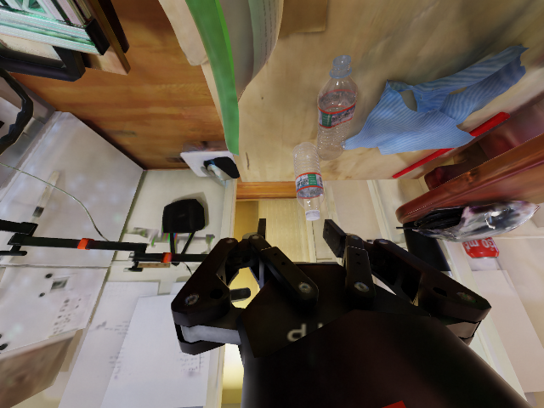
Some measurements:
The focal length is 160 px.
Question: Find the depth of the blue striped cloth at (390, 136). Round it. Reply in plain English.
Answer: I'd say 0.37 meters.

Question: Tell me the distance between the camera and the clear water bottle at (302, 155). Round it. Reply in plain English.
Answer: The camera is 0.39 meters from the clear water bottle at (302, 155).

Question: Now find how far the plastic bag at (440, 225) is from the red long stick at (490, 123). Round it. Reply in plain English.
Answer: roughly 0.25 meters

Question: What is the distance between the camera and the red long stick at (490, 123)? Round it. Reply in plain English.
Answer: Approximately 0.35 meters.

